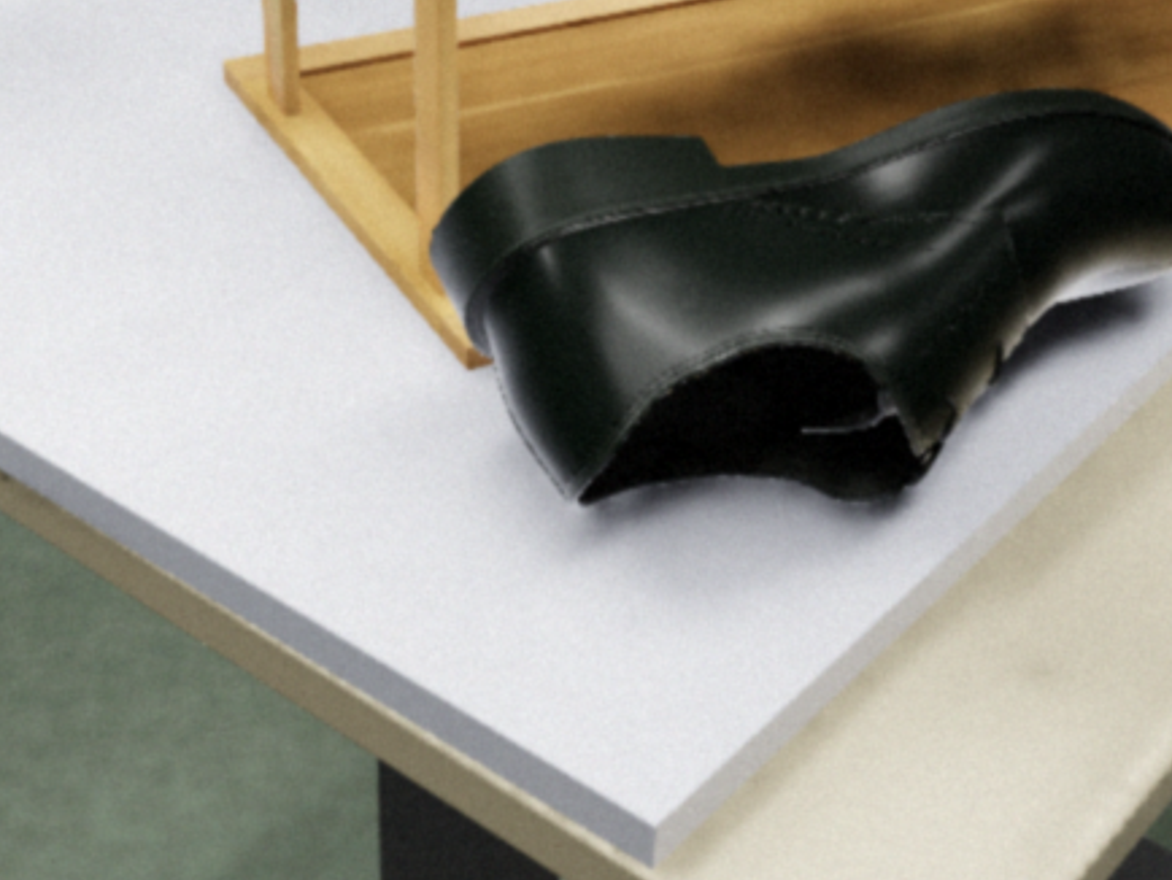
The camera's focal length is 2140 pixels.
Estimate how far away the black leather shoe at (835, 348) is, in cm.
67.3
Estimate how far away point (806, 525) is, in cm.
66.7
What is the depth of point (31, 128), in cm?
81.0
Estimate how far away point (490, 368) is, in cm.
71.6
